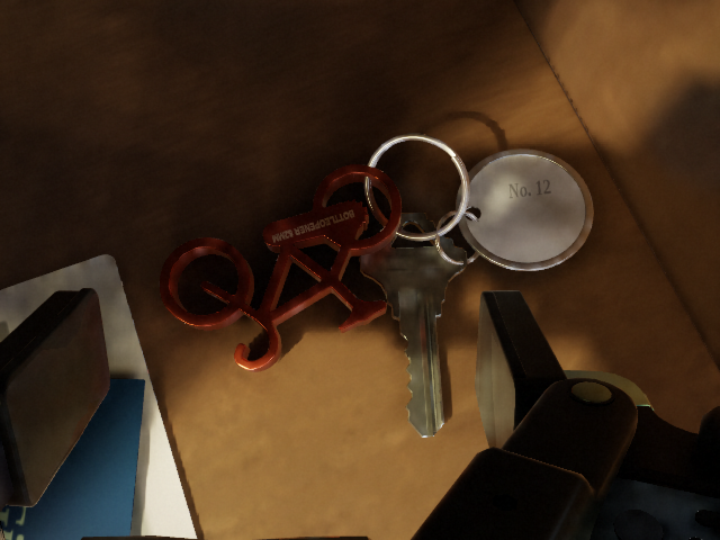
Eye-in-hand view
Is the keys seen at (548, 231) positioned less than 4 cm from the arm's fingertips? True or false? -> False.
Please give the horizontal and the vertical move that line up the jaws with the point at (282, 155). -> Left 0.6 cm, up 2.3 cm.
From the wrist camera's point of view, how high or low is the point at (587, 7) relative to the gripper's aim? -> Up 5.7 cm.
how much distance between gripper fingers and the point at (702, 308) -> 9.0 cm.
